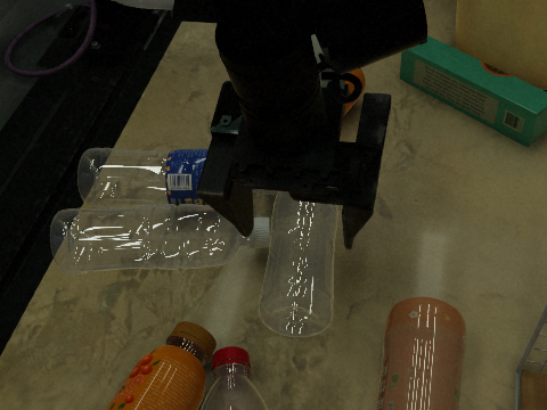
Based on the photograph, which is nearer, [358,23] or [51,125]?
[358,23]

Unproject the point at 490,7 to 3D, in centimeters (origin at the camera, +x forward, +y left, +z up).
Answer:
(77.6, -24.8, 22.6)

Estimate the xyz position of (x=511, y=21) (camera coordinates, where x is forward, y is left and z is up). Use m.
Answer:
(0.767, -0.268, 0.208)

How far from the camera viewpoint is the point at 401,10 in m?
0.39

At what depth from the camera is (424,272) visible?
0.65 meters

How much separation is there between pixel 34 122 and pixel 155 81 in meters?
0.16

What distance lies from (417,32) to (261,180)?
150 millimetres

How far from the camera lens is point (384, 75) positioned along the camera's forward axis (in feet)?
2.85

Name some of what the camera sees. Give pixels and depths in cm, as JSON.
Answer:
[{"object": "clear plastic bottle", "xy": [293, 294], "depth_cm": 56.7}, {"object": "teal long box", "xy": [522, 100], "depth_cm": 73.9}]

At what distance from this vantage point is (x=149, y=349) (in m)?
0.61

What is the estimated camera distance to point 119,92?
897mm

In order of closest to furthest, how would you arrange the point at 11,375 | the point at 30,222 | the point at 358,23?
the point at 358,23, the point at 11,375, the point at 30,222

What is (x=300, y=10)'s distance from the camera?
14.86 inches

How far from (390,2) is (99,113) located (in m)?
0.55

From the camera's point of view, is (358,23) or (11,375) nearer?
(358,23)

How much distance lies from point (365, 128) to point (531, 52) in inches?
14.78

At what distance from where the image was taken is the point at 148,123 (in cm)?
83.5

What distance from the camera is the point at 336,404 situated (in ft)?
1.86
